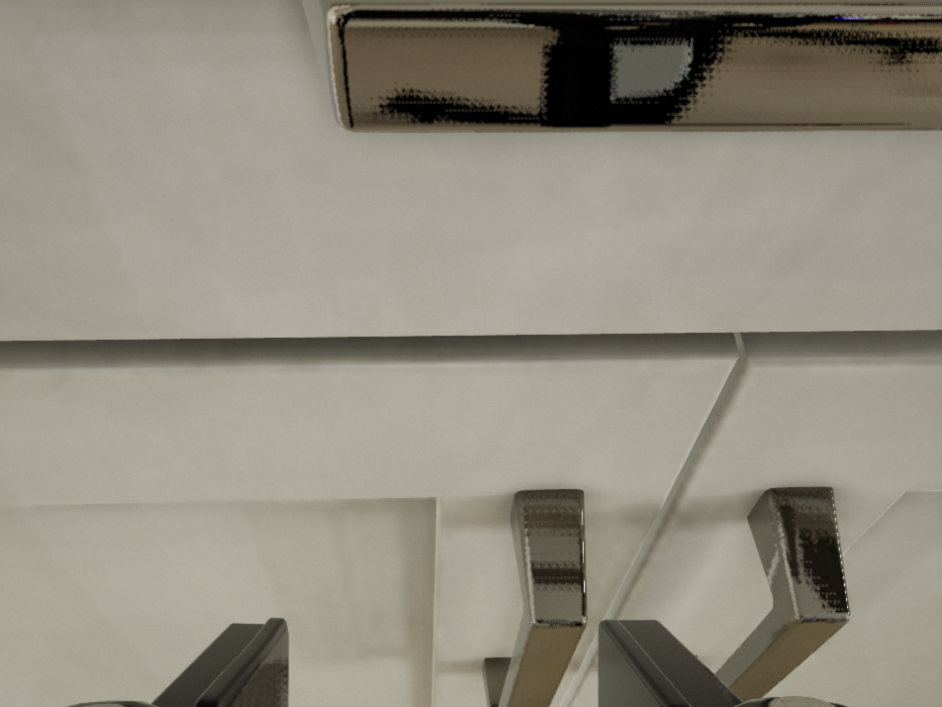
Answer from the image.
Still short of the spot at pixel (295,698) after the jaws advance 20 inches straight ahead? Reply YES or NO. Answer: NO
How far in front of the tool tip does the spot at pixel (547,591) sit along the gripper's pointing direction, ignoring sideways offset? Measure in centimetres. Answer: 9.0
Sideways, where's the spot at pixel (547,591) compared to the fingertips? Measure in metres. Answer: 0.024 right
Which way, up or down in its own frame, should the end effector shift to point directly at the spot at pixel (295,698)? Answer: down
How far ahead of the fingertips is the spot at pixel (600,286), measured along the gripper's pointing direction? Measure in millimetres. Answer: 34
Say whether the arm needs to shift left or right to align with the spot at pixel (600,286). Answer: right
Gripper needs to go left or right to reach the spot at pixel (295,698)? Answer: left
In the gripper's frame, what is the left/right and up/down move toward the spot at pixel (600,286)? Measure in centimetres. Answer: 2.6 right; 5.7 up
